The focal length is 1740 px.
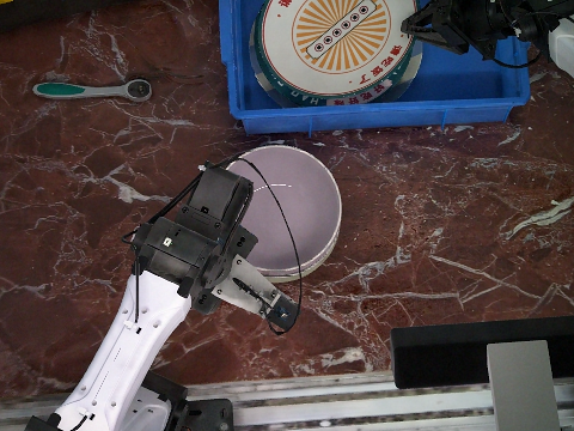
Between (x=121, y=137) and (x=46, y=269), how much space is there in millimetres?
194

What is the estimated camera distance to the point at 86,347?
2.103 m

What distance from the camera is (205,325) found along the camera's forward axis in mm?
2112

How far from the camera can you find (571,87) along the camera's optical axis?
86.82 inches

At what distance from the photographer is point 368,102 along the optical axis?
2.156m

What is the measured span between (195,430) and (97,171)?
0.354 meters

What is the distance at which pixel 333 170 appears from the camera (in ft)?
7.124

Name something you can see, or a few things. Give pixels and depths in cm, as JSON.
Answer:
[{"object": "ratchet wrench", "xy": [133, 91], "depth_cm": 218.4}]

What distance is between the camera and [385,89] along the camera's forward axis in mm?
2163

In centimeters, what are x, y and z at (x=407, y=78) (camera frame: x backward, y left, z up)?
(-218.3, -15.1, 17.2)

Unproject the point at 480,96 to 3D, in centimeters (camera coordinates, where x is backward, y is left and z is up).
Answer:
(-219.9, -24.4, 15.0)

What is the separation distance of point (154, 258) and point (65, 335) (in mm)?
432

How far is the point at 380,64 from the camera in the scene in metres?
2.086

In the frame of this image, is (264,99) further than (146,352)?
Yes

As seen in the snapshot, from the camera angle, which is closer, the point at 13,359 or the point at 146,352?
the point at 146,352

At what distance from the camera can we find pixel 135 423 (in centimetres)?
183.3

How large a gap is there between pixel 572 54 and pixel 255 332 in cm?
53.2
